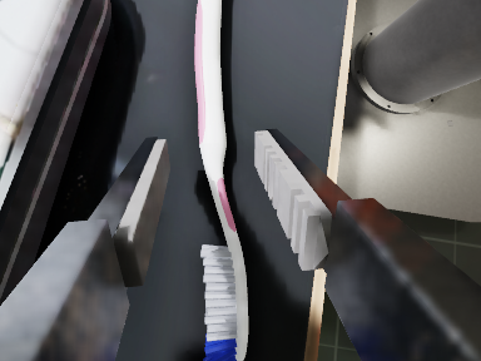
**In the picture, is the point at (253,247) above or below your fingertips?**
below

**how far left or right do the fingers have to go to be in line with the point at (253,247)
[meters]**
0.017 to the right

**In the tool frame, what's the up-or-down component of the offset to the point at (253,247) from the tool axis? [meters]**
0.047 down

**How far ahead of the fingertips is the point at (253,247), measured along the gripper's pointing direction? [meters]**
0.005

